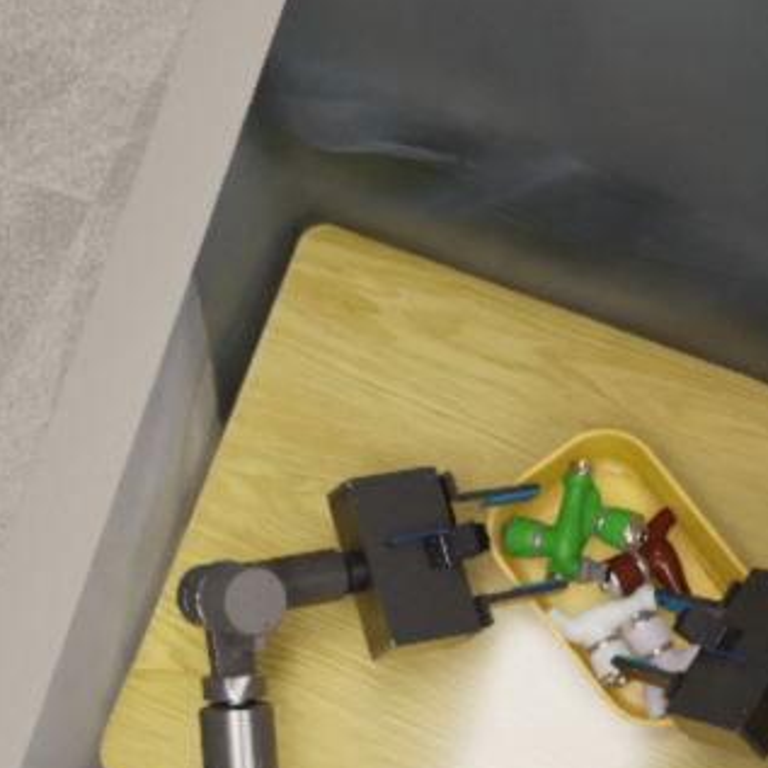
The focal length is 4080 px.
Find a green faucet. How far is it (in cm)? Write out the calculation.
Position in the image: (546, 536)
Opposite edges: (499, 537), (583, 523)
Size in pixels = √((583 - 499)² + (537 - 523)²) = 85 px
Actual size ≈ 7.1 cm
Distance = focal length · actual size / size in pixels = 4080 · 7.1 / 85 = 340.8 cm
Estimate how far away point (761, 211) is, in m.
3.007
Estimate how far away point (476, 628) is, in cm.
330.3
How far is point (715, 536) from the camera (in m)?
3.363
